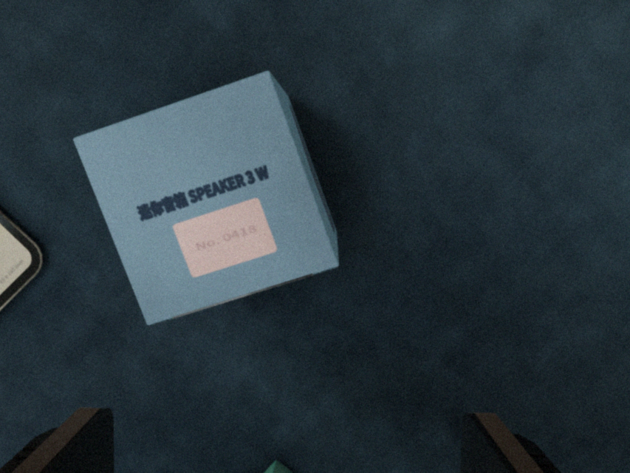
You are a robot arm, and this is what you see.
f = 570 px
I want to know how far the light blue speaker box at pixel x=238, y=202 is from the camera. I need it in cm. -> approx. 19.4 cm
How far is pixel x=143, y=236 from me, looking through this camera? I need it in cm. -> approx. 19.6 cm
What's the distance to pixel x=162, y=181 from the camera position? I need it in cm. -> approx. 19.3 cm
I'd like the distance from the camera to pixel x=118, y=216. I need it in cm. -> approx. 19.6 cm
